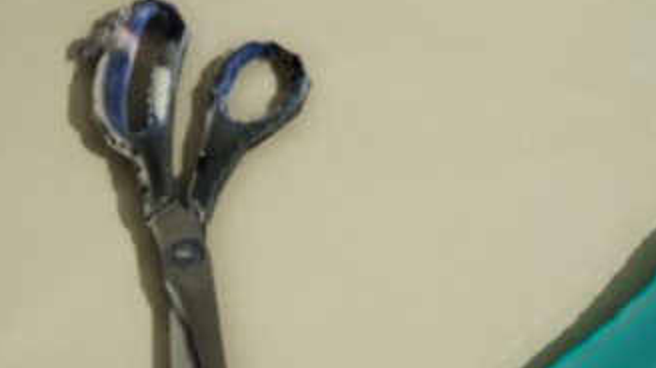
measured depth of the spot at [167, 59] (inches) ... 14
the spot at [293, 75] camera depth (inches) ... 14
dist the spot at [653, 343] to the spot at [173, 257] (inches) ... 6
